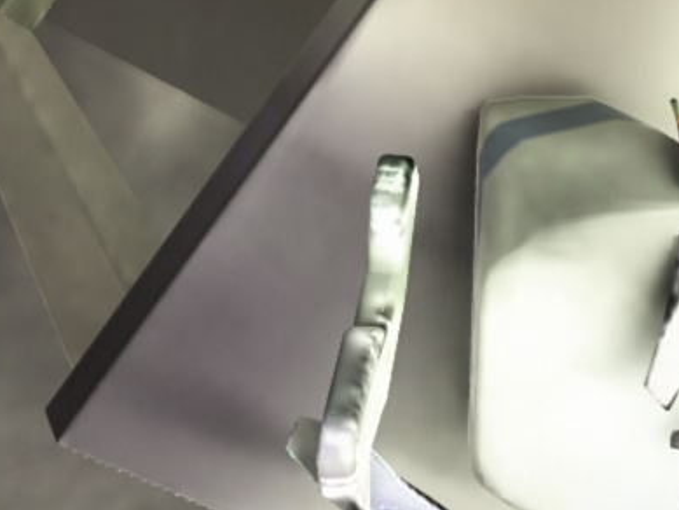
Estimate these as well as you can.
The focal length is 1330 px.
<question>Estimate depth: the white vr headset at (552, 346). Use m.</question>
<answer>Approximately 0.467 m.</answer>
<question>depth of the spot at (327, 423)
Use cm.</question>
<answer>Approximately 40.9 cm.</answer>
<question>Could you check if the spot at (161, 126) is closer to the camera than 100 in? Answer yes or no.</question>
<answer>Yes.</answer>
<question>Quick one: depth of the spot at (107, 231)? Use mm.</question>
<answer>Approximately 624 mm.</answer>
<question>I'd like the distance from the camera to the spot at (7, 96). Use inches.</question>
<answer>Approximately 31.6 in.</answer>
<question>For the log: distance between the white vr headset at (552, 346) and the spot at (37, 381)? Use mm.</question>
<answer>Approximately 951 mm.</answer>
